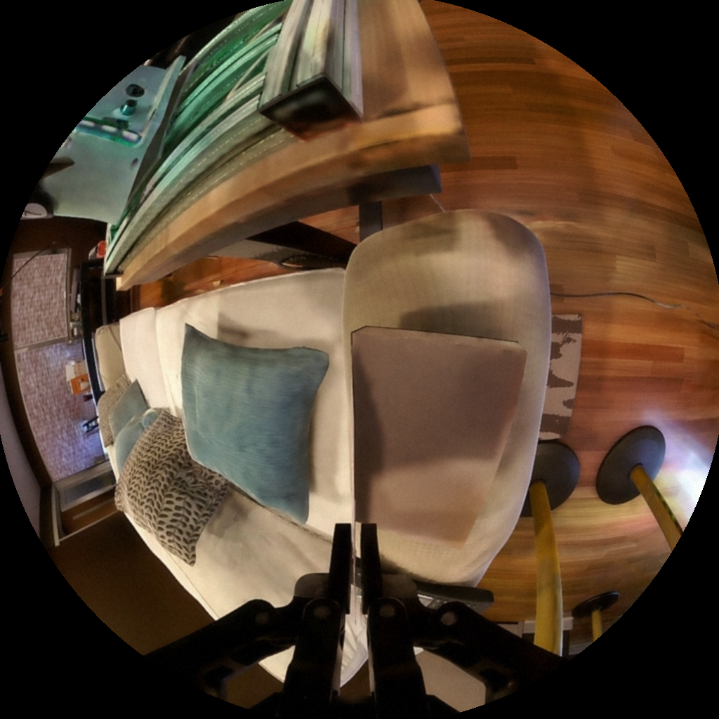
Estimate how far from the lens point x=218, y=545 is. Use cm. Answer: 53.0 cm
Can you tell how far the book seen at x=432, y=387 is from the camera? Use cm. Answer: 13.7 cm
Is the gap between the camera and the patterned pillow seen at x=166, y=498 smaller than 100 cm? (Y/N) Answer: Y
